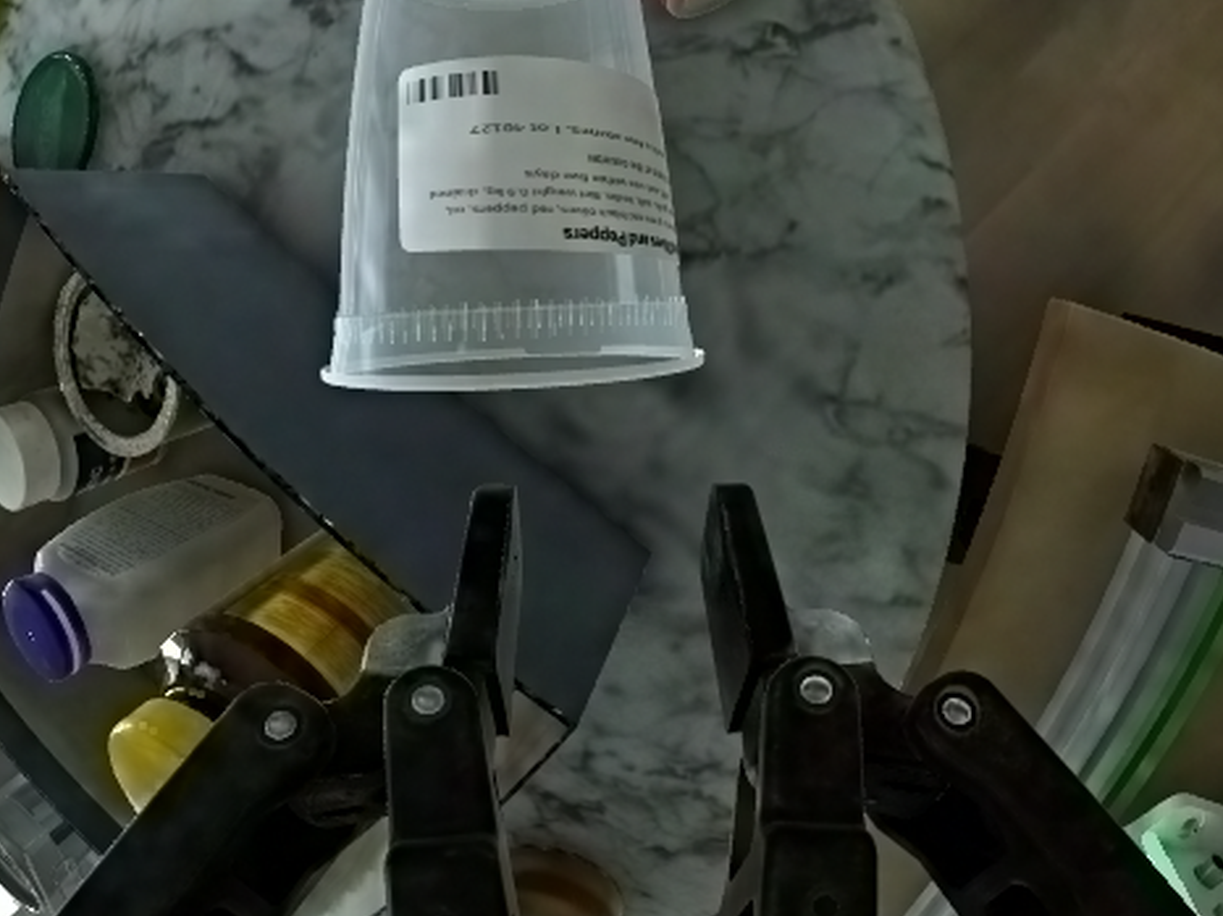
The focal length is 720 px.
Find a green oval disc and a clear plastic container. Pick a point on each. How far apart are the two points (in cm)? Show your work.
Green oval disc: at (56, 111), depth ≈ 31.6 cm
Clear plastic container: at (471, 195), depth ≈ 16.7 cm
Difference across the image ≈ 28.7 cm
Depth difference = 31.6 - 16.7 = 14.9 cm
Straight-line distance = √(difference across the image² + depth difference²) = √(28.7² + 14.9²) = 32.3 cm
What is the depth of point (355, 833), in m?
0.083
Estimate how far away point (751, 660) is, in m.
0.087
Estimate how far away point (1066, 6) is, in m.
0.782
